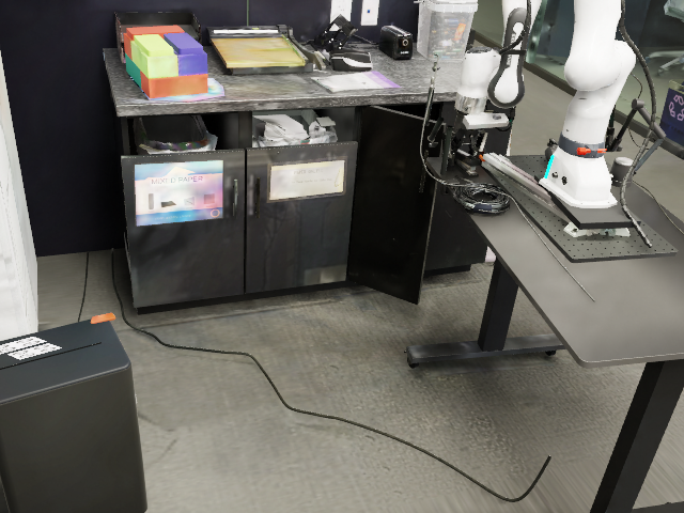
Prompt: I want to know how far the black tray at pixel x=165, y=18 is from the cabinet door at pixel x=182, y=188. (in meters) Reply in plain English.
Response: Roughly 0.73 m.

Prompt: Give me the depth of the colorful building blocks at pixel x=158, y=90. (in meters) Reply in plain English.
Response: Close to 2.31 m.

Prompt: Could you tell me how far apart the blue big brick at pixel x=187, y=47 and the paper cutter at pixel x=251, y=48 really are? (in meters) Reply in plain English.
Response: I'd say 0.43 m.

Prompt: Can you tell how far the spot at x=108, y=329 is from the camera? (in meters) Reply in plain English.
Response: It's roughly 1.84 m from the lens.

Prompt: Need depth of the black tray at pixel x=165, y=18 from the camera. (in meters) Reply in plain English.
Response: That's 2.75 m.

